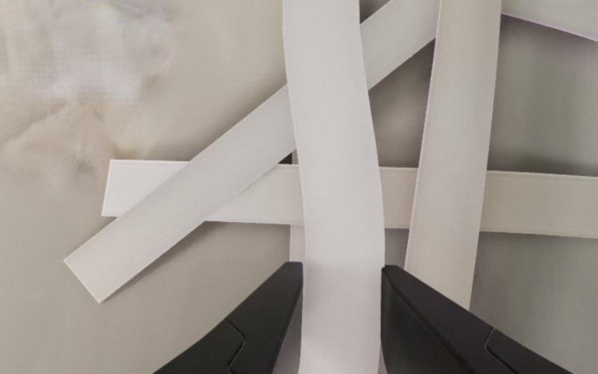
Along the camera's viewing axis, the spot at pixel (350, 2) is four inches out.
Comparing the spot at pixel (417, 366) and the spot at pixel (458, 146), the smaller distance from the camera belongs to the spot at pixel (417, 366).
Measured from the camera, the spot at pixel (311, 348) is four inches away.
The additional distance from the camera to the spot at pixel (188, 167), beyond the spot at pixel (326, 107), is two inches.
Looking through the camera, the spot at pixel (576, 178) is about six inches away.
